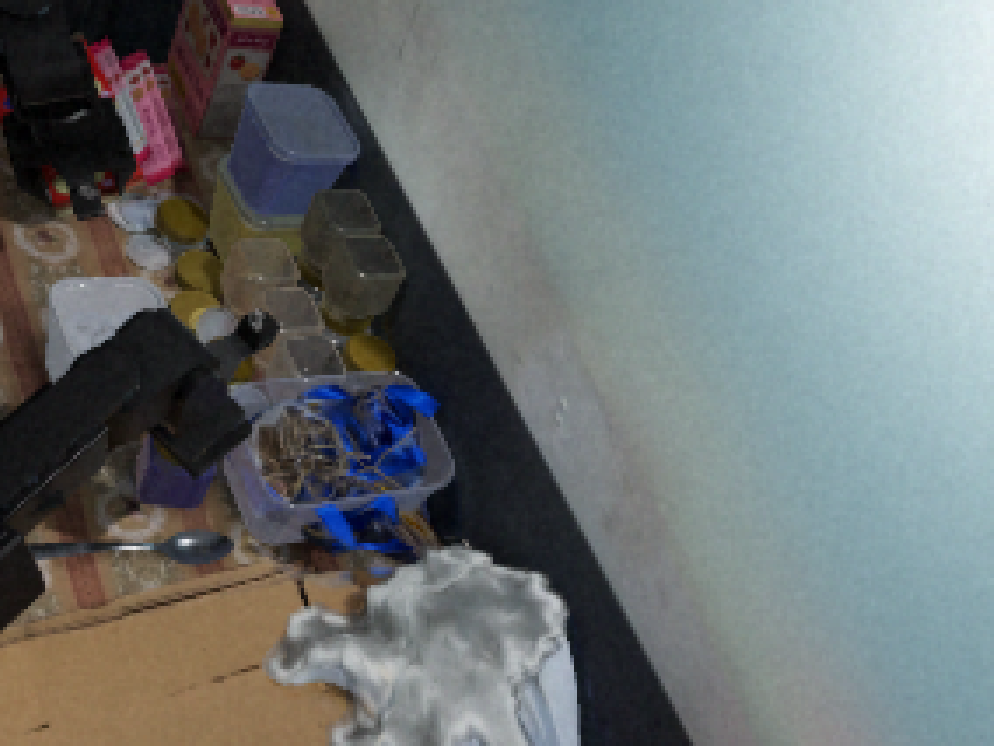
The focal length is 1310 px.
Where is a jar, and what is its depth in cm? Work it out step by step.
Pixel: (369, 260)
Edges: (343, 314), (382, 235)
Size in the image = √((382 - 343)² + (314 - 235)²) = 88 px
Real size ≈ 9.4 cm
Depth = focal length · real size / size in the image = 1310 · 9.4 / 88 = 139.9 cm
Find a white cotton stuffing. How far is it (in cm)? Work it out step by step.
Pixel: (463, 684)
Edges: (270, 648), (577, 688)
Size in the image = √((577 - 270)² + (688 - 648)²) = 310 px
Real size ≈ 29.2 cm
Depth = focal length · real size / size in the image = 1310 · 29.2 / 310 = 123.4 cm
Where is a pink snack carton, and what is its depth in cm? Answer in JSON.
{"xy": [211, 50], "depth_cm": 150.7}
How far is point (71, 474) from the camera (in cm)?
96.2
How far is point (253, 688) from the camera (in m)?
1.215
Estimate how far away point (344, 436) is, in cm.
138.3
